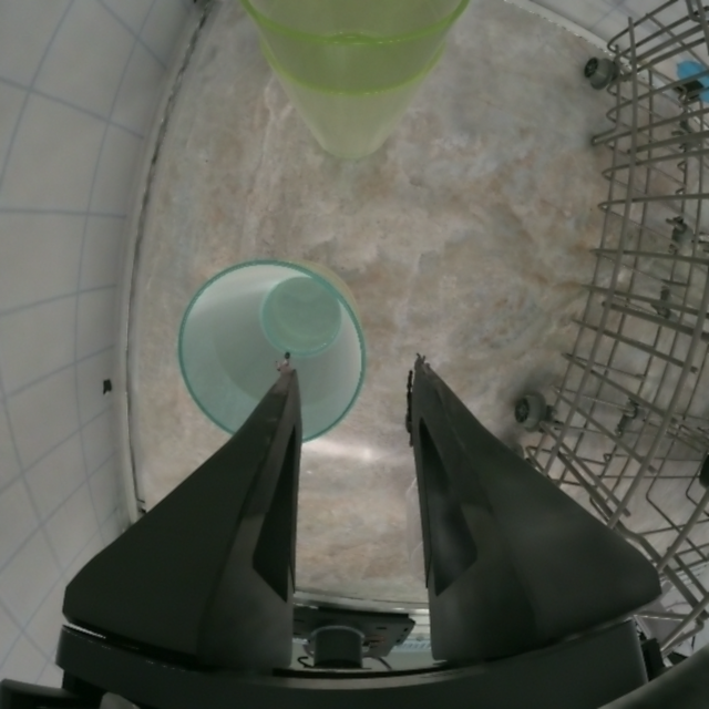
Which one is more in the foreground, the tall clear green cup near (365, 119) or the grey wire dish rack near (534, 419)? I'd say the tall clear green cup.
In this picture, how far from the camera is point (643, 337)? [mm] I'd say 289mm.
What's the distance to point (476, 295) from the camera position? [mm] I'd say 277mm.
